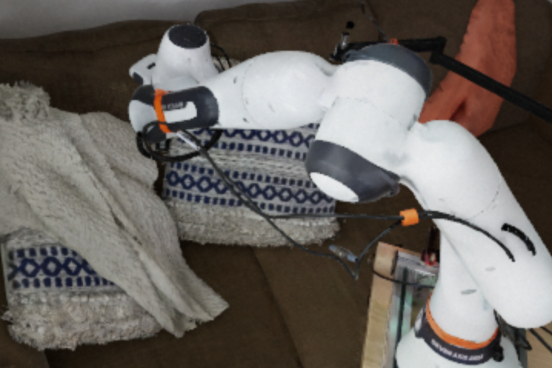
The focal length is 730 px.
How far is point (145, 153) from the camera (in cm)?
123.2
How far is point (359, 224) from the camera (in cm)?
195.0
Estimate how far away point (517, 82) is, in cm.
226.4
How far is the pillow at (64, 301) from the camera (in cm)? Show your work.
Actual span ≈ 19.8 cm
Endpoints: (29, 346), (92, 268)
Span in the image = √((92 − 29)² + (346 − 268)²) = 100 px
Depth = focal length × actual span / span in the image = 730 × 19.8 / 100 = 144.5 cm
